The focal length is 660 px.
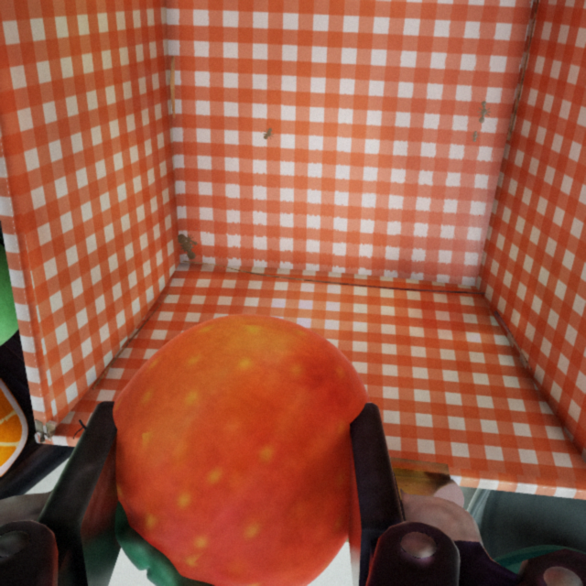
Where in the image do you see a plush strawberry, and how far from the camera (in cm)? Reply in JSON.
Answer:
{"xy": [275, 444], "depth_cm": 11.7}

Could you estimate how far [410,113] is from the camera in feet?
0.802

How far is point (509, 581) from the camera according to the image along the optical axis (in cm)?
9.5

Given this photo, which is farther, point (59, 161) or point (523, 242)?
point (523, 242)

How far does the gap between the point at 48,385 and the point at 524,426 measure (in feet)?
0.499

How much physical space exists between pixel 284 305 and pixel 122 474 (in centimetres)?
14.3

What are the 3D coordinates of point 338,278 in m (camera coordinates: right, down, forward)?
(0.018, -0.006, 0.270)

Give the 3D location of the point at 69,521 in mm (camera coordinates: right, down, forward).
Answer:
(-35, 35, 102)

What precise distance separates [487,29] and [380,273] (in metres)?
0.098

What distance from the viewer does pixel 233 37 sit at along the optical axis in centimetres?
23.9

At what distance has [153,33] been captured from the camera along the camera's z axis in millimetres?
231

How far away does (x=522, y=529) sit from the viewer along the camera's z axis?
1.068ft

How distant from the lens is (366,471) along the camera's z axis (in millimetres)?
113

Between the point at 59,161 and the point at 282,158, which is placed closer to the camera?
the point at 59,161

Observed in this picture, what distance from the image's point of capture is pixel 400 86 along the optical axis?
241 millimetres

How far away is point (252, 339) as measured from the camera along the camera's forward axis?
0.128 m

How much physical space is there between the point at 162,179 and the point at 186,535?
165 mm
